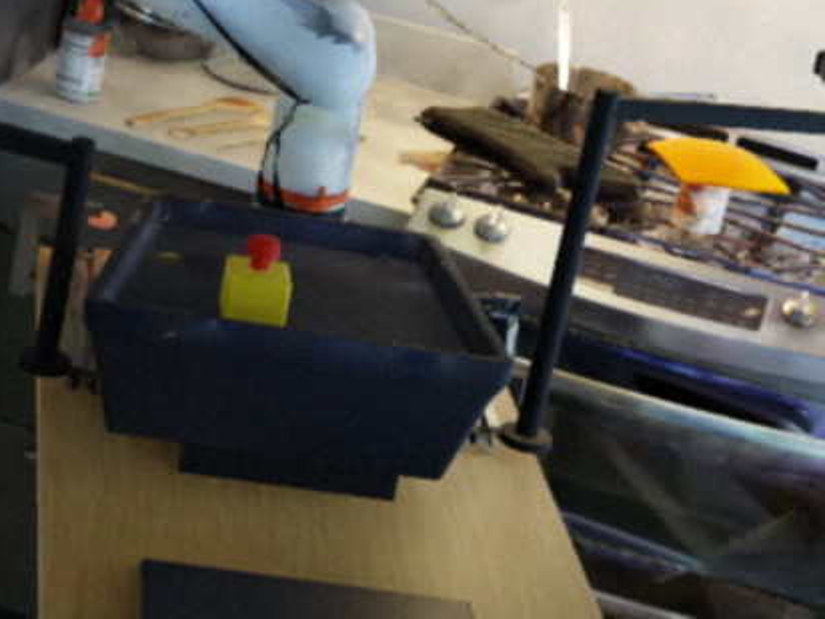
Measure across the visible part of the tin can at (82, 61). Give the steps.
Actual size ≈ 7.0 cm
Endpoints: (58, 57), (103, 65)
Size in the image = √((103 - 58)² + (65 - 57)²) = 46 px
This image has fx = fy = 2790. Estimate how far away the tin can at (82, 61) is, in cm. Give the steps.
Distance = focal length · actual size / size in the image = 2790 · 7.0 / 46 = 424.6 cm
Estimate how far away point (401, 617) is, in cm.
277.0
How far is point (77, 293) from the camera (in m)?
3.435
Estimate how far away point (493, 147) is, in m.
4.185
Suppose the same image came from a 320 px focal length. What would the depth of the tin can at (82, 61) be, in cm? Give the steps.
Distance = focal length · actual size / size in the image = 320 · 7.0 / 46 = 48.7 cm
